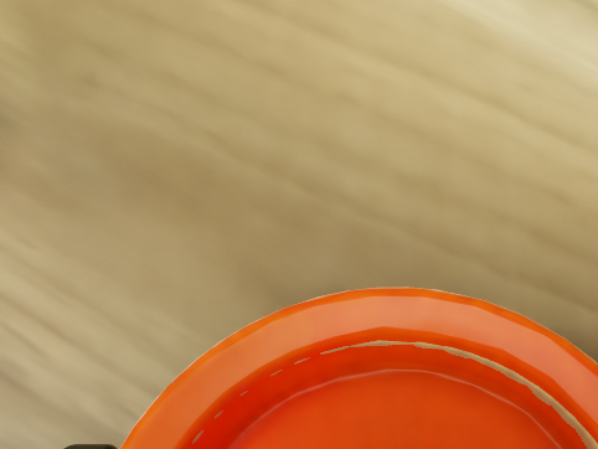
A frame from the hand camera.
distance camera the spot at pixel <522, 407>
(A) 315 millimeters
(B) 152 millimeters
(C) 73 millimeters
C
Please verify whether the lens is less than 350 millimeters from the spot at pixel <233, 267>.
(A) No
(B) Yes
B
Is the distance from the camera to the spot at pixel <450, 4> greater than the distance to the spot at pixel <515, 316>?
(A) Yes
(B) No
A
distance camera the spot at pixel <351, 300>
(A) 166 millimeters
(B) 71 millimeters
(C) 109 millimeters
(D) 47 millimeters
B
